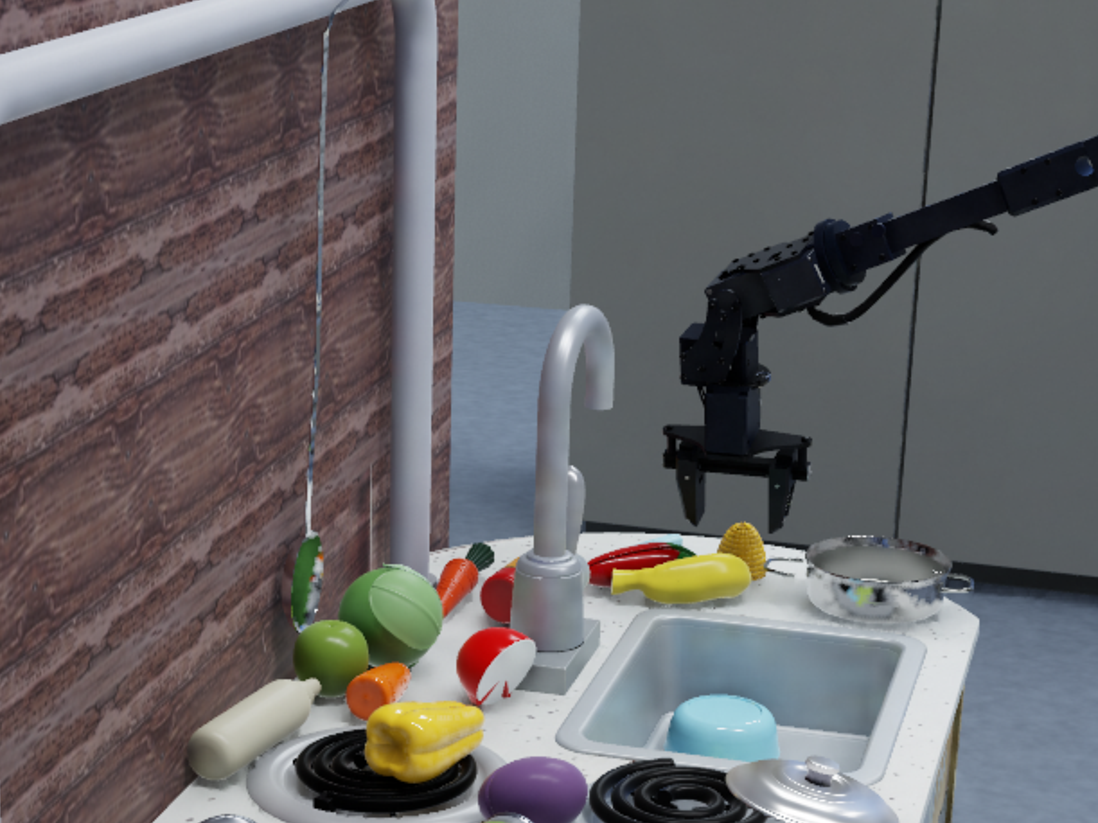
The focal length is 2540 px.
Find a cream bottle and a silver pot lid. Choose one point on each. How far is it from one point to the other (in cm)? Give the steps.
Cream bottle: pixel (225, 746), depth ≈ 141.8 cm
Silver pot lid: pixel (816, 802), depth ≈ 136.6 cm
Difference across the image ≈ 32.4 cm
Depth difference = 141.8 - 136.6 = 5.2 cm
Straight-line distance = √(difference across the image² + depth difference²) = √(32.4² + 5.2²) = 32.8 cm
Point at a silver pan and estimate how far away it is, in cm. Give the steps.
Location: (858, 581)
Edges: (808, 579), (972, 579)
Apparent span = 972 - 808 = 164 px
Real span ≈ 11.2 cm
Distance = focal length · real span / apparent span = 2540 · 11.2 / 164 = 173.5 cm
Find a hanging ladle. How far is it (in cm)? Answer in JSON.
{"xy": [297, 583], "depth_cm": 157.3}
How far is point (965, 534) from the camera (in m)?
3.271
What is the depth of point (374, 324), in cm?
167.7
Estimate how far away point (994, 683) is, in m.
3.007
